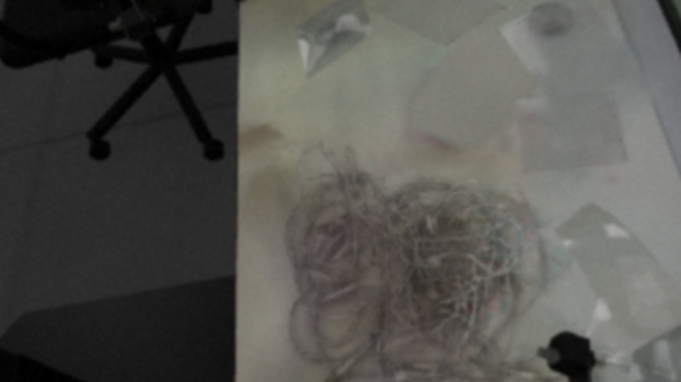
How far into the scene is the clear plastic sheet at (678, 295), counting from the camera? 626 mm
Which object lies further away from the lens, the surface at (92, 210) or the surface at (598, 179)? the surface at (92, 210)
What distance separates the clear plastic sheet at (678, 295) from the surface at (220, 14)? 1756 mm
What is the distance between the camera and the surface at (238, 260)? 800 mm
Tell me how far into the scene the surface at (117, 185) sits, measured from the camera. 1880 mm
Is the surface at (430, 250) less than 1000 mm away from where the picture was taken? yes
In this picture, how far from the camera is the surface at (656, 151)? 734 mm
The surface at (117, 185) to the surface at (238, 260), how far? 1186 mm
